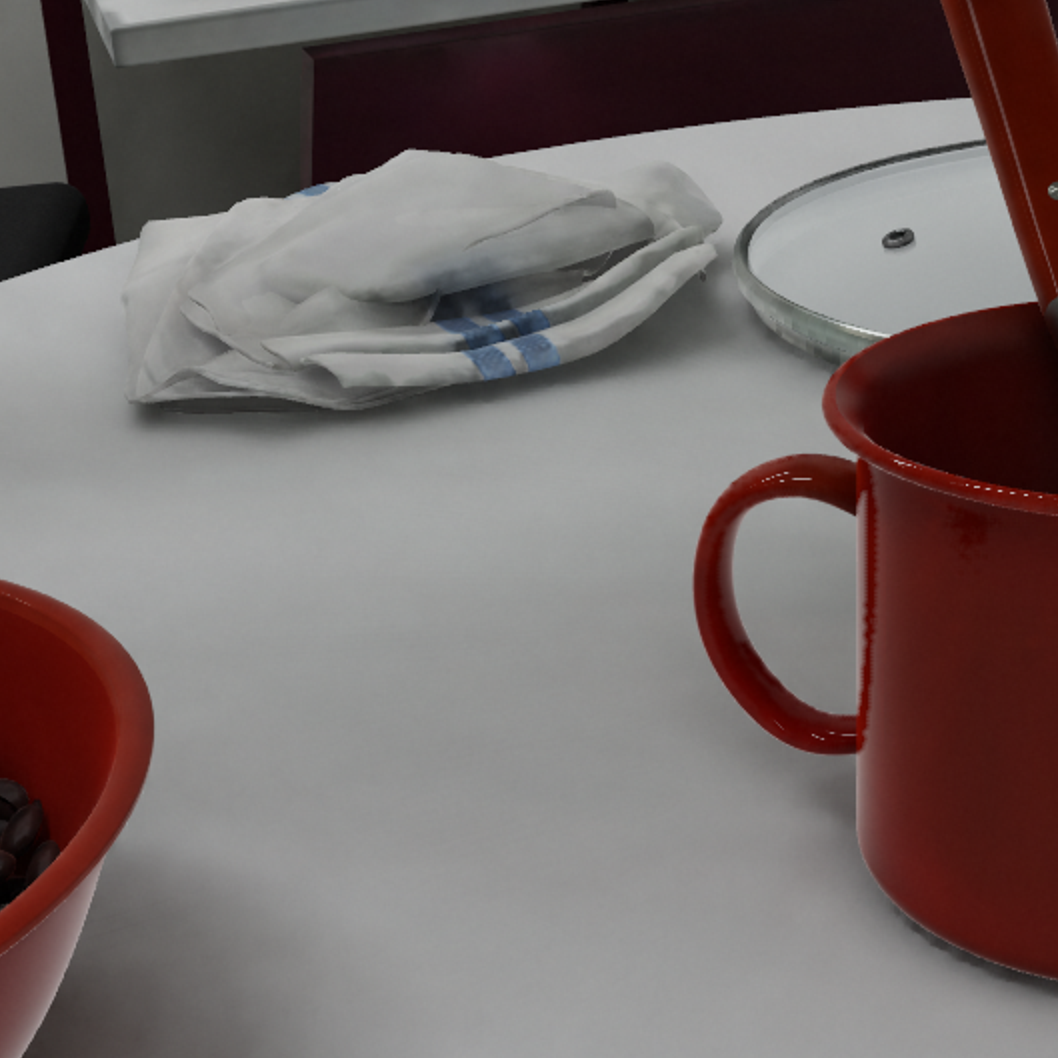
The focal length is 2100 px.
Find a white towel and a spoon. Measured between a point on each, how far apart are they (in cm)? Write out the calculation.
White towel: at (543, 283), depth: about 62.8 cm
Spoon: at (1007, 7), depth: about 37.2 cm
Offset across the image: about 5.2 cm
Depth offset = 62.8 - 37.2 = 25.6 cm
Distance = sqrt(offset across the image^2 + depth offset^2) = sqrt(5.2^2 + 25.6^2) = 26.1 cm
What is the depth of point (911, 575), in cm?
30.8
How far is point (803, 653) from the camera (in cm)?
42.5
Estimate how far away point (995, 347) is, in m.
0.350
